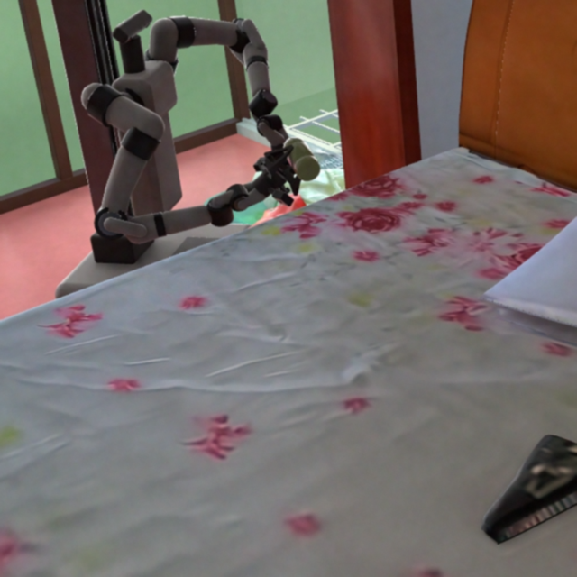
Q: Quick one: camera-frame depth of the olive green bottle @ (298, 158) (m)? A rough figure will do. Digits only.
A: 3.2
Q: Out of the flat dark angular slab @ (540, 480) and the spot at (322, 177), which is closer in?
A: flat dark angular slab @ (540, 480)
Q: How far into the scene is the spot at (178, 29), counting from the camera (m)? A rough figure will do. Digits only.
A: 3.4
